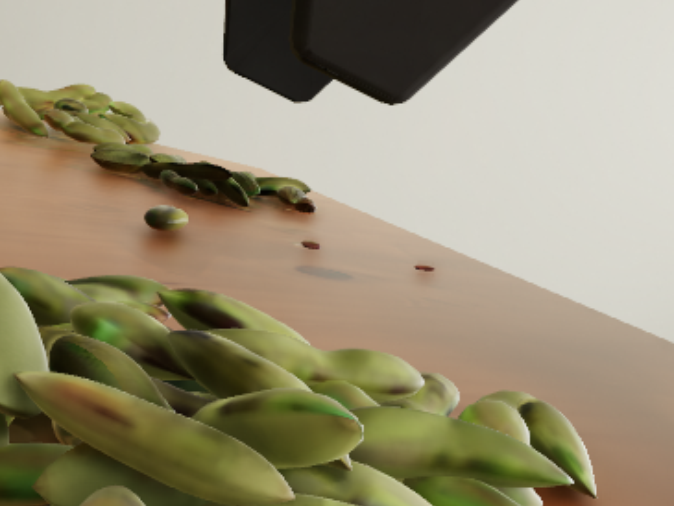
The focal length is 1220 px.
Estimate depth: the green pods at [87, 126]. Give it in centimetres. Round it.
49 centimetres
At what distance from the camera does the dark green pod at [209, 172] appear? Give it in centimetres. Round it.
43 centimetres
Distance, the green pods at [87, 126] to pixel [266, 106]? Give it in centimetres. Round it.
82 centimetres
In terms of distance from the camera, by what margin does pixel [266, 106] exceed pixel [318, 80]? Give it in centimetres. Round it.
112 centimetres
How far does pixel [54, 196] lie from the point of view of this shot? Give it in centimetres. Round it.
37 centimetres
